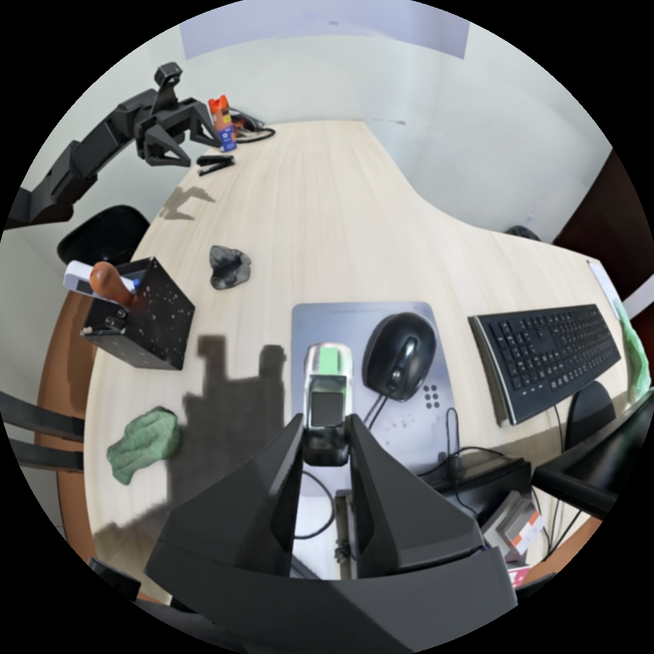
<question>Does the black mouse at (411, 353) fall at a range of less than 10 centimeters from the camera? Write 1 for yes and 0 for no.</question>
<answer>0</answer>
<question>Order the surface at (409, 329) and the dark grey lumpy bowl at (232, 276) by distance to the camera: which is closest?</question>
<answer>the surface at (409, 329)</answer>
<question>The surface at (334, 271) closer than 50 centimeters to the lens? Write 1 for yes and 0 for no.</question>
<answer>1</answer>
